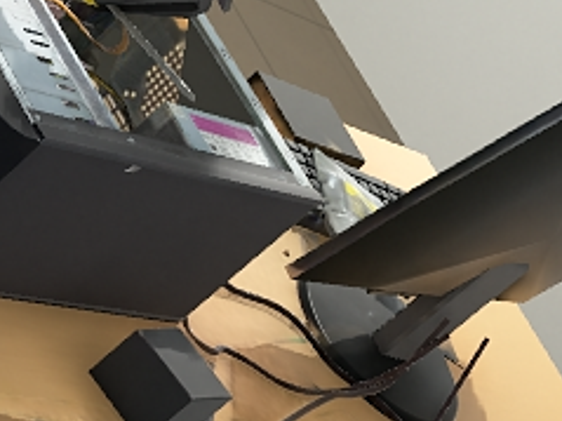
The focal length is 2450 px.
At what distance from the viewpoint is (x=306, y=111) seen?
2.620 m

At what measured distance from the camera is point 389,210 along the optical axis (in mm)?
2103

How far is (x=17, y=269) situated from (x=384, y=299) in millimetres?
666

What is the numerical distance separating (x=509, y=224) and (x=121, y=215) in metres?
0.447

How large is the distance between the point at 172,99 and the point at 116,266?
0.231m

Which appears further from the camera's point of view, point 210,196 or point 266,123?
point 266,123

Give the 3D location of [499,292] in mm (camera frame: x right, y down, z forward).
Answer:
(208, 78, 2339)

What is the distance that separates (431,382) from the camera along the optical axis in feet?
7.834

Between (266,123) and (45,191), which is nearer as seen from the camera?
(45,191)

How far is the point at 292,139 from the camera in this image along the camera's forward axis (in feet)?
8.356

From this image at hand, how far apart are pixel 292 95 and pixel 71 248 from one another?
79.3 cm

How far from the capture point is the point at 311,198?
78.67 inches

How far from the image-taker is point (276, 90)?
2.591 metres

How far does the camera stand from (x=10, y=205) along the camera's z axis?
69.19 inches

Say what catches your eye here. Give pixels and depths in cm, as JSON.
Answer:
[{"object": "black cable", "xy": [302, 412], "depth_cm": 213.7}, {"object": "black speaker", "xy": [172, 405], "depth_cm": 187.7}]

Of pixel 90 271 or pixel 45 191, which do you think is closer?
pixel 45 191

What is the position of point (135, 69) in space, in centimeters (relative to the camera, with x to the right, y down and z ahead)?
(-12.7, -12.3, 213.2)

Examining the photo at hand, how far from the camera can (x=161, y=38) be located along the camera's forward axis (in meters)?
2.122
